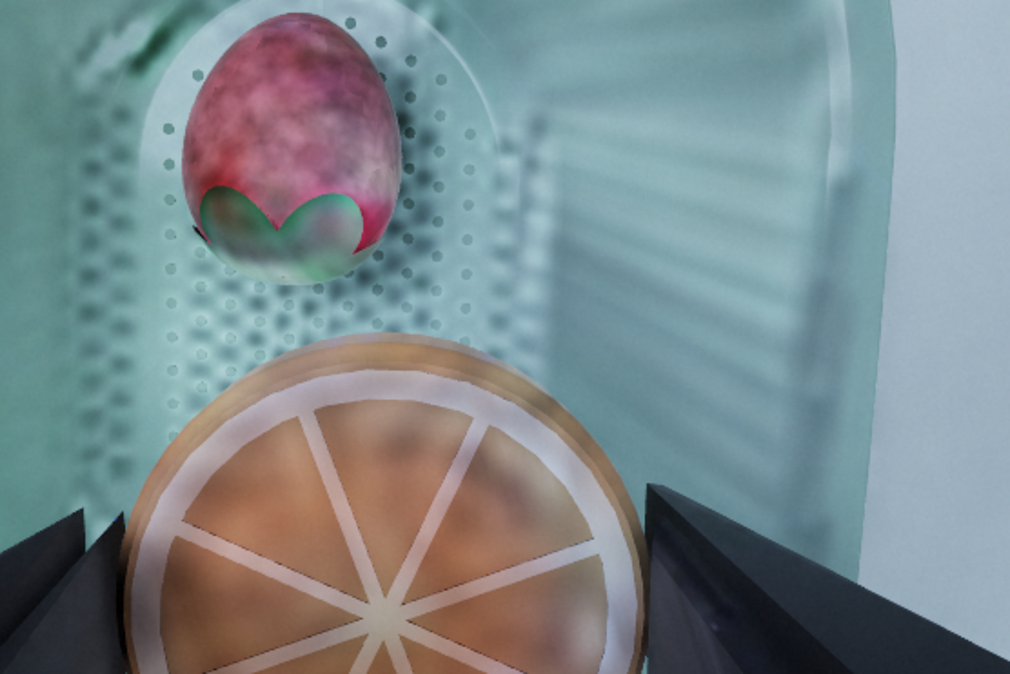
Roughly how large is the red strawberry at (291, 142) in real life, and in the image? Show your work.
True span: about 5.9 cm
Edges: (291, 12), (291, 284)
Apparent span = 284 - 12 = 272 px
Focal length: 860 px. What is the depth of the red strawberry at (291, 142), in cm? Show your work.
Depth = focal length * true span / apparent span = 860 * 5.9 / 272 = 18.7 cm
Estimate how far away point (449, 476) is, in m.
0.086
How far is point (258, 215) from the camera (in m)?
0.172
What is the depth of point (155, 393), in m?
0.226
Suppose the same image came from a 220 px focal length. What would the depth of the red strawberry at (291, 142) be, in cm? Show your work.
Depth = focal length * true span / apparent span = 220 * 5.9 / 272 = 4.8 cm
